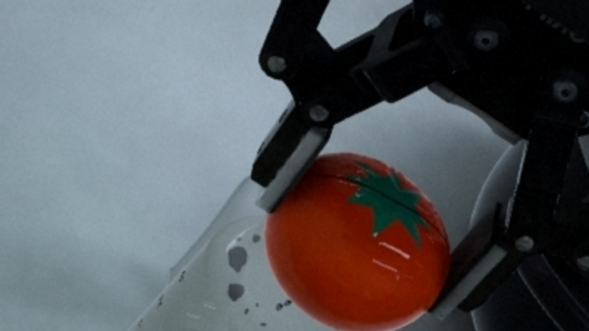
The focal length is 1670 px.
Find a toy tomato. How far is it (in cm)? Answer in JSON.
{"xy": [325, 233], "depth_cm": 49.5}
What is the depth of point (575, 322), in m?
0.550
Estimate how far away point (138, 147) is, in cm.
67.9
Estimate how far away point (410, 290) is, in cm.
50.1
